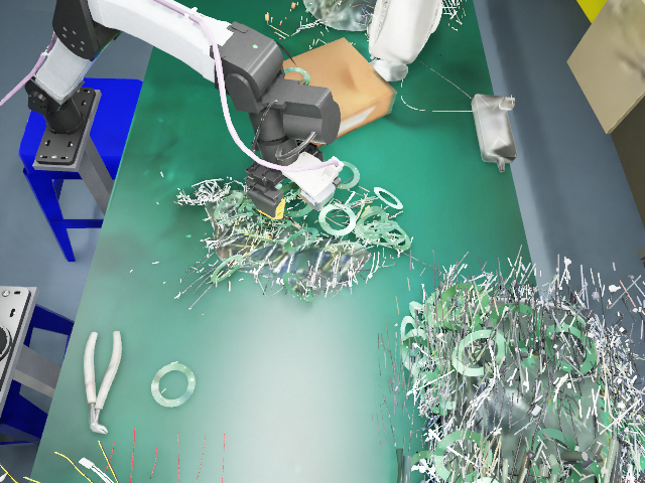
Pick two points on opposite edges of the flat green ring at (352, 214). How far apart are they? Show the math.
Physical size ≈ 5.8 cm
Edges: (335, 204), (350, 232)
Size in pixels = √((350 − 335)² + (232 − 204)²) = 32 px
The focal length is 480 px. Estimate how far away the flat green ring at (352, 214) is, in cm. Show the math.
Distance = focal length × physical size / size in pixels = 480 × 5.8 / 32 = 87.0 cm
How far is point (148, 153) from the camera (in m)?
0.966
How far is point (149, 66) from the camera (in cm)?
108.2
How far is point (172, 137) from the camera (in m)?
0.991
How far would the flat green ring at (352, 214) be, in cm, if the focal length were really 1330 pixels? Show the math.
Distance = focal length × physical size / size in pixels = 1330 × 5.8 / 32 = 241.1 cm
